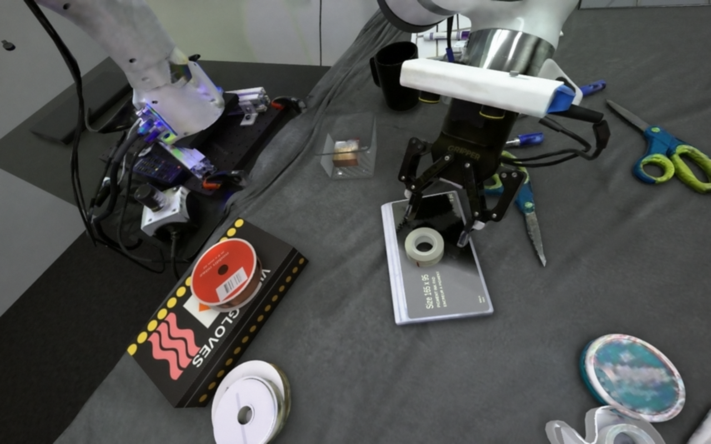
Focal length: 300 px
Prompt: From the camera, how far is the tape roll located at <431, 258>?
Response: 39.9 centimeters

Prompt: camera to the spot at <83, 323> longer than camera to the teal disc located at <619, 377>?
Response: yep

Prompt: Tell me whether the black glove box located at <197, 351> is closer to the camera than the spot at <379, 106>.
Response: yep

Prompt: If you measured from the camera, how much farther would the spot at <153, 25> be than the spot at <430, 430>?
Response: 19.3 centimeters

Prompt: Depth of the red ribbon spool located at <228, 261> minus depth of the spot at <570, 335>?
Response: 7.2 centimeters

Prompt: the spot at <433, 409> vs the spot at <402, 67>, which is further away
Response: the spot at <433, 409>

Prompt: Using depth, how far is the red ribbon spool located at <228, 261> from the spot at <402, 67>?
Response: 33.0 centimeters

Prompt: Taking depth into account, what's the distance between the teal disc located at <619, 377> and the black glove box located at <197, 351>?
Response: 47.9 centimeters

